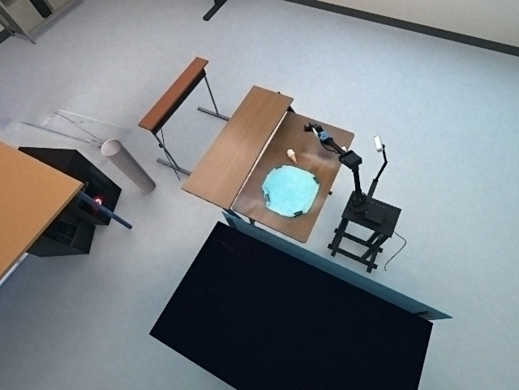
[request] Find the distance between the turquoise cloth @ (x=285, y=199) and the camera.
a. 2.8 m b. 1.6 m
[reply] b
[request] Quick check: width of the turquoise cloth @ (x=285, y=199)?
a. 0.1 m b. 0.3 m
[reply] b
